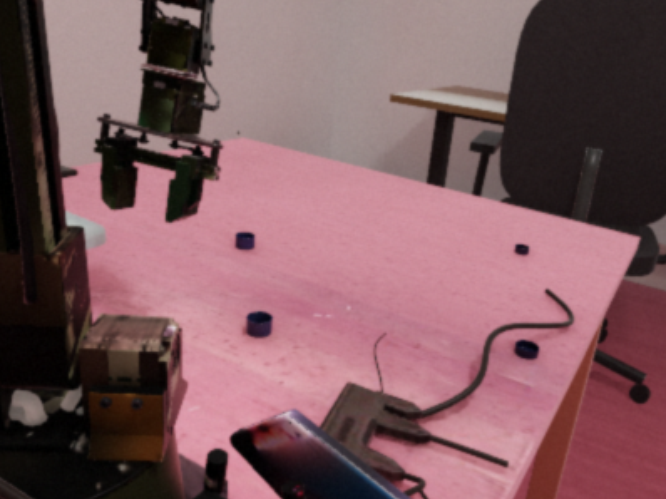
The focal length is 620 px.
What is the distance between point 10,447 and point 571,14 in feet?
4.748

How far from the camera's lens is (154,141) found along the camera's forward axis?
235.4 cm

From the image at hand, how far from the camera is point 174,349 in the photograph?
274 mm

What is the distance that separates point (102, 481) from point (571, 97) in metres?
1.457

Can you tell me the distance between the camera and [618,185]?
151.0 centimetres

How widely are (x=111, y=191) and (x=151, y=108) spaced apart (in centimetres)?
7.1

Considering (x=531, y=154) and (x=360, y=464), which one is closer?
(x=360, y=464)

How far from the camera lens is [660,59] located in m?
1.350

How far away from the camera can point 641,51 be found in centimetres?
135.7

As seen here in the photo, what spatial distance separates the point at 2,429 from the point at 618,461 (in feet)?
5.308

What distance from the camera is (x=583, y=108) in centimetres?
146.0

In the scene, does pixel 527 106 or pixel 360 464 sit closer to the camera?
pixel 360 464

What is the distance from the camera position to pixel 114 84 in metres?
2.142

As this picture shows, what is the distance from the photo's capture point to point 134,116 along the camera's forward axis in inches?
88.44

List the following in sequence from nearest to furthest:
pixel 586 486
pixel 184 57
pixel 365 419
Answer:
pixel 365 419 < pixel 184 57 < pixel 586 486

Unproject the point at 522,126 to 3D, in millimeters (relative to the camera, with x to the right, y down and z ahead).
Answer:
(483, -312, 1536)

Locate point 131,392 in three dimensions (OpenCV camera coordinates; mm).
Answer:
(-80, 57, 254)

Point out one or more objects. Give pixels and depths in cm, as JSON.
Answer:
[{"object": "blue slab", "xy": [292, 444], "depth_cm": 29.2}]
